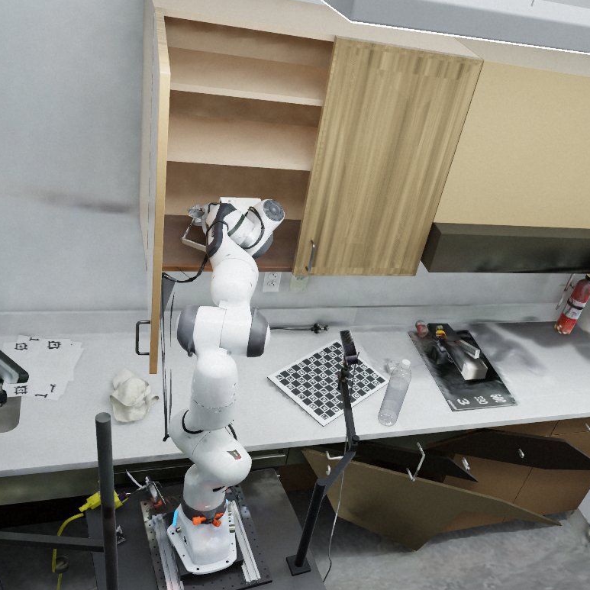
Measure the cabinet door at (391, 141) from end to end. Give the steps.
Physical size ≈ 75.2 cm
Edge pixels: (367, 275), (409, 46)
Size in pixels = √((409 − 367)² + (275 − 46)²) = 233 px
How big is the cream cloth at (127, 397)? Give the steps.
Physical size ≈ 16.8 cm
Edge pixels: (112, 413), (145, 380)
Size in pixels = √((145 − 112)² + (413 − 380)²) = 47 px
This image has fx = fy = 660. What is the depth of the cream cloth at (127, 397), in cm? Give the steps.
Depth = focal length × physical size / size in pixels = 660 × 16.8 / 47 = 235.9 cm
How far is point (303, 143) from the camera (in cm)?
210.1
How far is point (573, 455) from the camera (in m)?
2.962
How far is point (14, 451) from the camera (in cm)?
197.8
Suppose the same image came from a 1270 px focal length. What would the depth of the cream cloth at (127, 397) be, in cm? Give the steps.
Depth = focal length × physical size / size in pixels = 1270 × 16.8 / 47 = 454.0 cm
